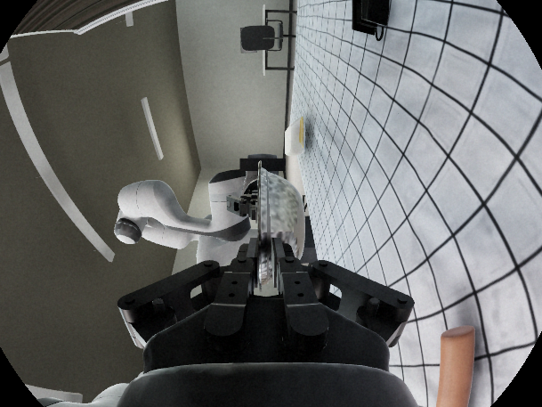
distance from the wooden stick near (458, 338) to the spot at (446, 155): 13 cm
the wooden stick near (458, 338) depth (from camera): 7 cm
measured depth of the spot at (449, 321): 10 cm
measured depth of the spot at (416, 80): 13 cm
